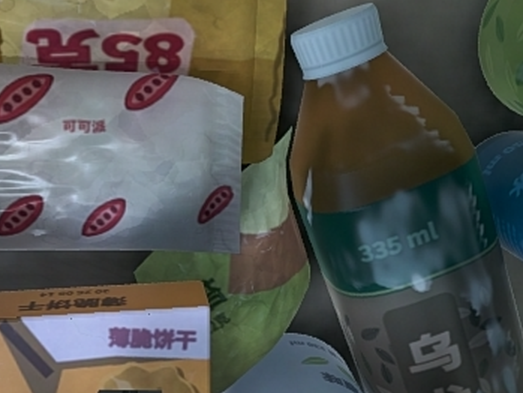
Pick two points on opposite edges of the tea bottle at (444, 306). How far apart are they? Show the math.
Actual size ≈ 6.0 cm
Endpoints: (347, 342), (510, 283)
Size in the image = √((510 - 347)² + (342 - 283)²) = 173 px
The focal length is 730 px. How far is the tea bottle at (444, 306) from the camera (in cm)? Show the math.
Distance = focal length · actual size / size in the image = 730 · 6.0 / 173 = 25.3 cm
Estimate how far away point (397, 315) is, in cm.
25.0
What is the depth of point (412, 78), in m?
0.24
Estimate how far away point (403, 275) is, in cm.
24.4
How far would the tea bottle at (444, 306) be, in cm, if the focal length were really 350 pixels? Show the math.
Distance = focal length · actual size / size in the image = 350 · 6.0 / 173 = 12.1 cm
